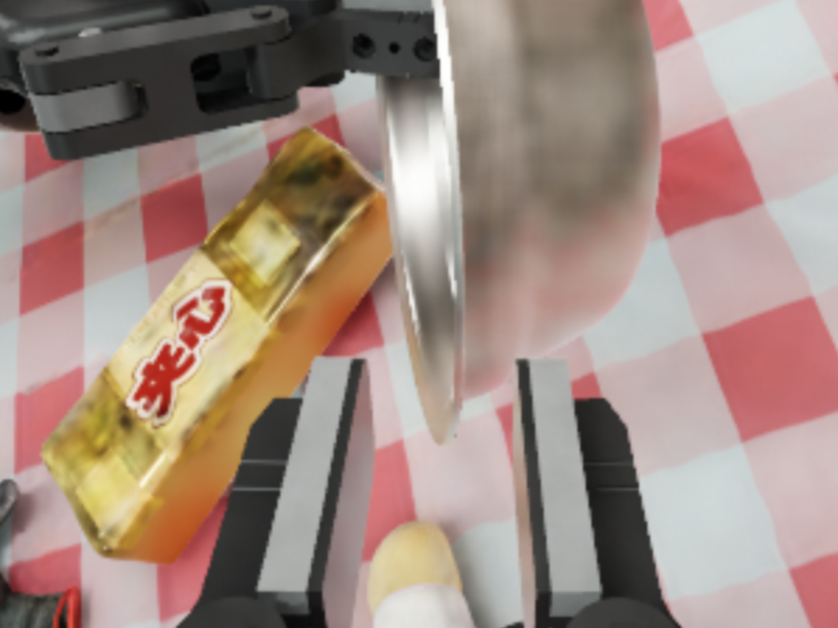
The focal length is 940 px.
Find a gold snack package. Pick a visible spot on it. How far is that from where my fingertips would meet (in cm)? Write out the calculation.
Where the fingertips would meet: at (441, 442), depth ≈ 12.6 cm
Gold snack package: at (225, 360), depth ≈ 35.7 cm
Forward = object depth - fingertip depth = 35.7 - 12.6 = 23.1 cm
Right of the fingertips ≈ -9.1 cm
Down from the fingertips ≈ 2.4 cm
Total distance = √(forward² + right² + down²) = √(23.1² + (-9.1)² + 2.4²) = 24.9 cm
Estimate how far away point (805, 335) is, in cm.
32.1
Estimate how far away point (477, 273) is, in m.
0.15
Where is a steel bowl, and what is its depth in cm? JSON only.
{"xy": [486, 172], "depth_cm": 14.4}
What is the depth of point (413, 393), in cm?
37.0
